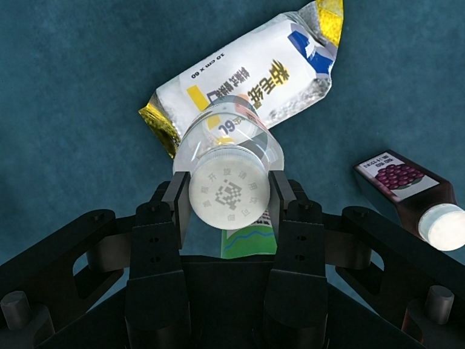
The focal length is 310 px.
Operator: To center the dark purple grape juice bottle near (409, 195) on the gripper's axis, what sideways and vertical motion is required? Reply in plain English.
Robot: 17.3 cm to the right and 6.3 cm down, then it's aligned.
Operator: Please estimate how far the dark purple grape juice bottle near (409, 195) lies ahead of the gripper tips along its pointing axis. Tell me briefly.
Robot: 13.4 cm in the pointing direction.
